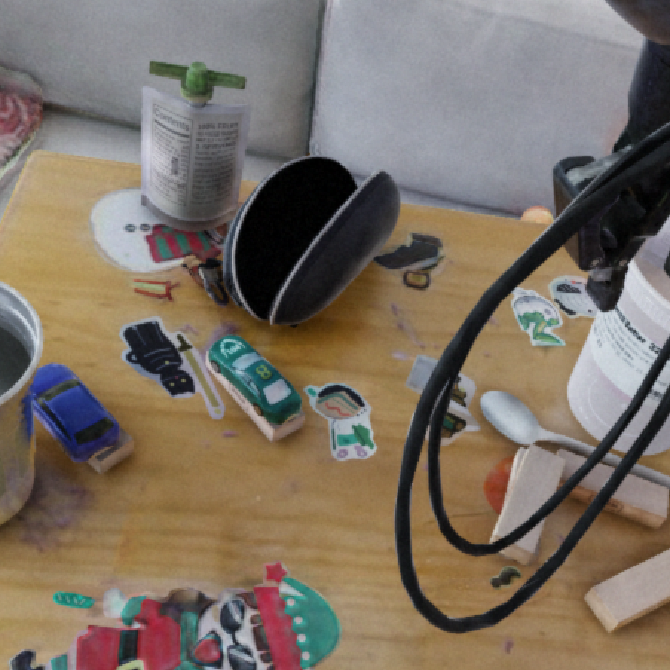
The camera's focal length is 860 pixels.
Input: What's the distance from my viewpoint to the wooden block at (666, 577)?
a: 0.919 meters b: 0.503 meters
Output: b
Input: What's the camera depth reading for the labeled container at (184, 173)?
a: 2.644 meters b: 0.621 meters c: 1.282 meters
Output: b
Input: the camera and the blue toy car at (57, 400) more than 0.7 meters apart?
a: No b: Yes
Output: a
